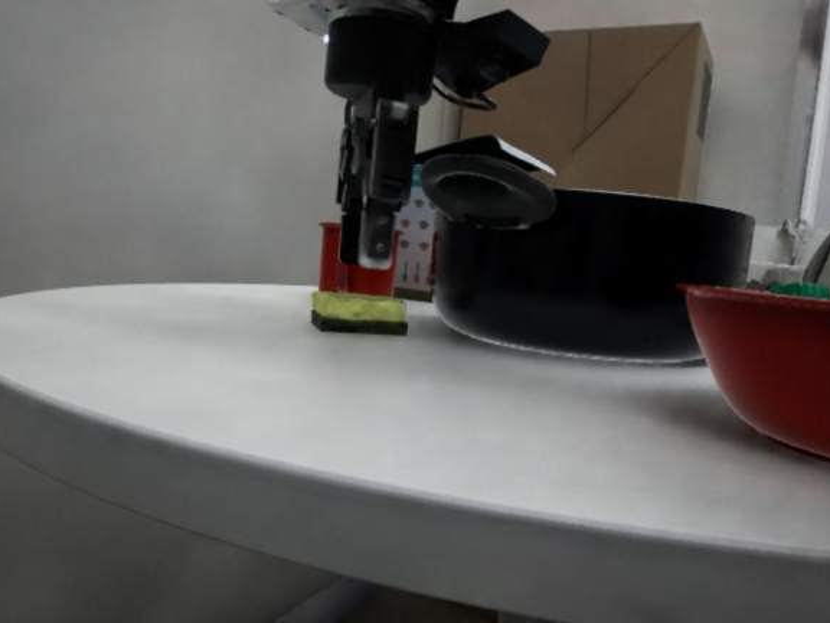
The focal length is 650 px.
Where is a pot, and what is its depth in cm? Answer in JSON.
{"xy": [496, 225], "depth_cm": 38.9}
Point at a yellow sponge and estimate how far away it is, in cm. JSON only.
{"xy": [358, 307], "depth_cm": 44.2}
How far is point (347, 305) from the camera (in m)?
0.44
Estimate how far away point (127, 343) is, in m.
0.32
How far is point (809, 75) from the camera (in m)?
1.57
